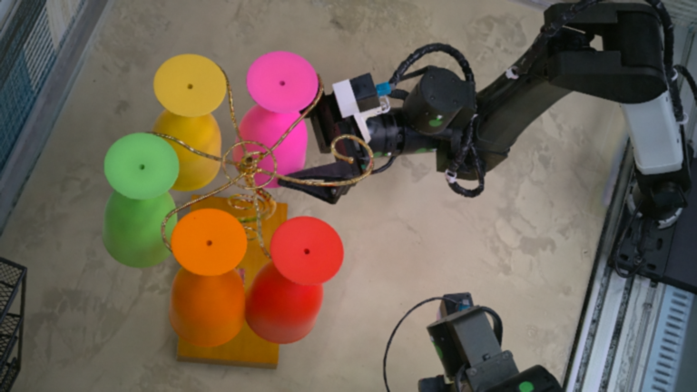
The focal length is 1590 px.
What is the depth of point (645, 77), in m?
1.67
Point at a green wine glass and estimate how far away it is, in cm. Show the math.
Pixel: (150, 163)
Edge pixels: (108, 199), (173, 201)
Span in the image = sqrt((173 - 108)**2 + (201 - 199)**2) = 65 px
Physical span ~ 6.9 cm
Distance = focal length * physical span / span in the image = 1590 * 6.9 / 65 = 168.8 cm
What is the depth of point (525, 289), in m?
1.98
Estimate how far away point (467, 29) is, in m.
2.15
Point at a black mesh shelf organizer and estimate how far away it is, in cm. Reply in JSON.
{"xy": [22, 317], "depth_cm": 161.8}
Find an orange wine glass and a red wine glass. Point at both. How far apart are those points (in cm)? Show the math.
Orange wine glass: at (197, 286), depth ~ 163.2 cm
Red wine glass: at (311, 252), depth ~ 160.2 cm
Difference across the image ~ 12.3 cm
Depth difference = 163.2 - 160.2 = 3.0 cm
Straight-line distance = sqrt(difference across the image**2 + depth difference**2) = sqrt(12.3**2 + 3.0**2) = 12.7 cm
